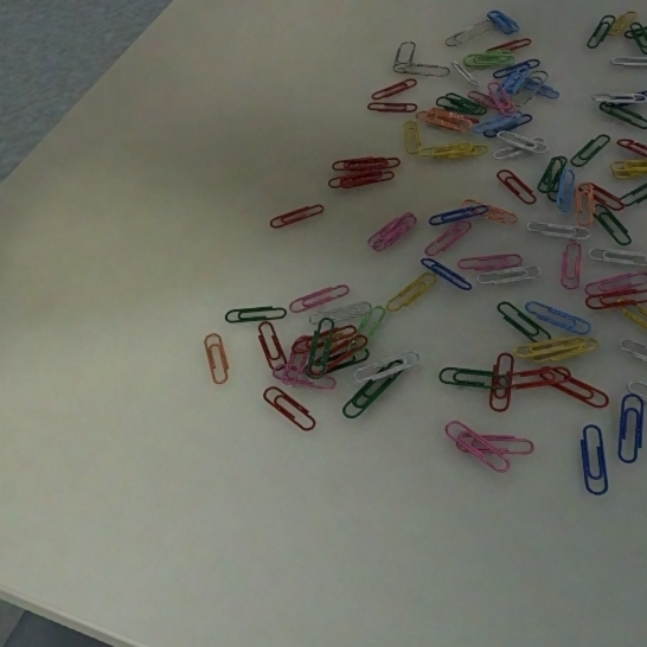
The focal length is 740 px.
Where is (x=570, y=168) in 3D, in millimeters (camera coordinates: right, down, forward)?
(114, -71, 345)

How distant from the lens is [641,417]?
0.260 metres

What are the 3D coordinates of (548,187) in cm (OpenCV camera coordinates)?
(10.2, -6.1, 33.8)

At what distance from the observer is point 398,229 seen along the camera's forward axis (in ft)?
1.103

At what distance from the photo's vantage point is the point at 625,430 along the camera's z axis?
259 millimetres

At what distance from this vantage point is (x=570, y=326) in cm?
29.2

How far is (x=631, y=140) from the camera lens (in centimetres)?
35.4

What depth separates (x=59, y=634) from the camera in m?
1.104

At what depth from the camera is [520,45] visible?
1.373ft

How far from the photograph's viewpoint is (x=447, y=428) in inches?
10.54

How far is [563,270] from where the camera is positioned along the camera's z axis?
0.310 m
